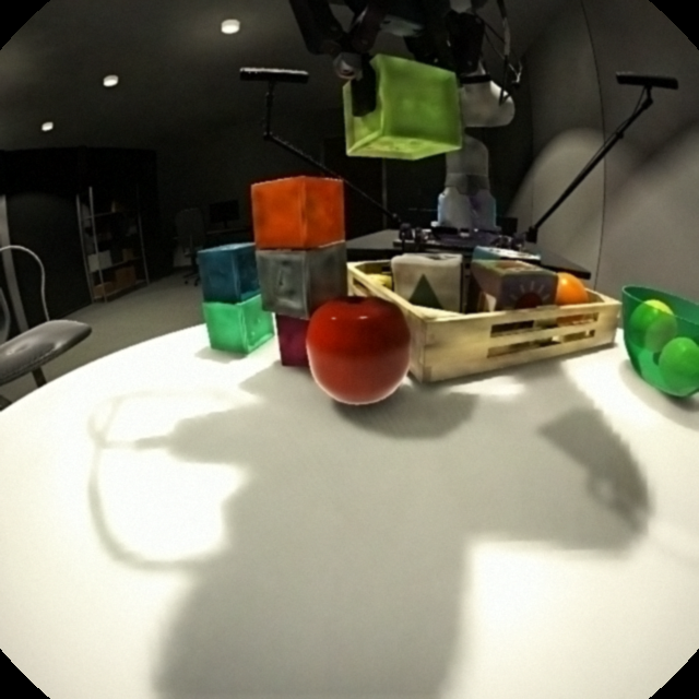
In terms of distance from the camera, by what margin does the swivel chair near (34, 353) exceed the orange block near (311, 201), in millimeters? 475 mm
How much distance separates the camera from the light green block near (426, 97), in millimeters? 138 mm
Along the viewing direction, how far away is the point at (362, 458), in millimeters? 180 mm
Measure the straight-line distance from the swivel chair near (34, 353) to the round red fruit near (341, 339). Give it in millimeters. 1169 mm
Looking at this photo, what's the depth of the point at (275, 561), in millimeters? 117 mm
